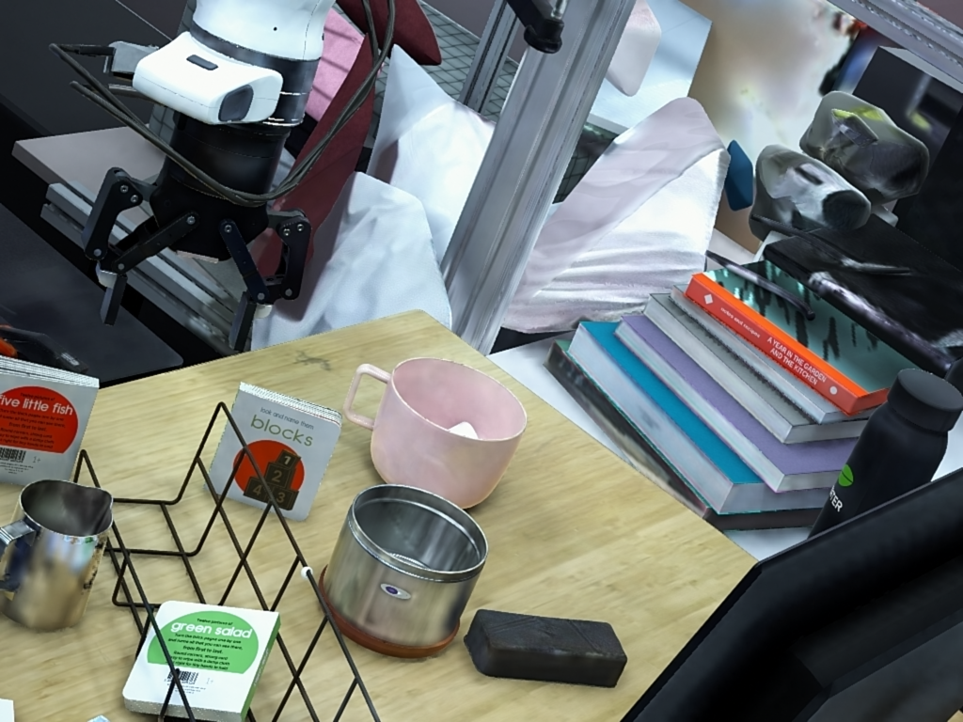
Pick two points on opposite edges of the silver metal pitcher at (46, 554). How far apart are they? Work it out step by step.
Physical span ≈ 11.0 cm
Edge pixels: (25, 626), (69, 481)
Span in pixels = √((69 − 25)² + (626 − 481)²) = 152 px
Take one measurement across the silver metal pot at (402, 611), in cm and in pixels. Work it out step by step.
Physical span ≈ 11.2 cm
Edge pixels: (335, 545), (469, 598)
Span in pixels = √((469 − 335)² + (598 − 545)²) = 144 px
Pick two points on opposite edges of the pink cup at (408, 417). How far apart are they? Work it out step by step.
Physical span ≈ 15.7 cm
Edge pixels: (346, 397), (515, 453)
Span in pixels = √((515 − 346)² + (453 − 397)²) = 178 px
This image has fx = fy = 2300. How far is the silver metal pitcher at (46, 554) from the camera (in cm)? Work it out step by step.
Distance from the camera = focal length × physical span ÷ span in pixels = 2300 × 11.0 ÷ 152 = 166.4 cm
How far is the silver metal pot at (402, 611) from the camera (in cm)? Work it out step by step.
Distance from the camera = focal length × physical span ÷ span in pixels = 2300 × 11.2 ÷ 144 = 178.9 cm
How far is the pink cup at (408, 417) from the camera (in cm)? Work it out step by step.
Distance from the camera = focal length × physical span ÷ span in pixels = 2300 × 15.7 ÷ 178 = 202.9 cm
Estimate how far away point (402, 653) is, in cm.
179.1
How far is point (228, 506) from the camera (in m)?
1.895
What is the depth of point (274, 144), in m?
1.523
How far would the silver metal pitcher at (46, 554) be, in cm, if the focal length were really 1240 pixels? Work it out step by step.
Distance from the camera = focal length × physical span ÷ span in pixels = 1240 × 11.0 ÷ 152 = 89.7 cm
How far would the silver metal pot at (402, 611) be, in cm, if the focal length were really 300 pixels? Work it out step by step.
Distance from the camera = focal length × physical span ÷ span in pixels = 300 × 11.2 ÷ 144 = 23.3 cm
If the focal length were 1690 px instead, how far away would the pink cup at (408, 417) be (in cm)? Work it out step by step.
Distance from the camera = focal length × physical span ÷ span in pixels = 1690 × 15.7 ÷ 178 = 149.1 cm
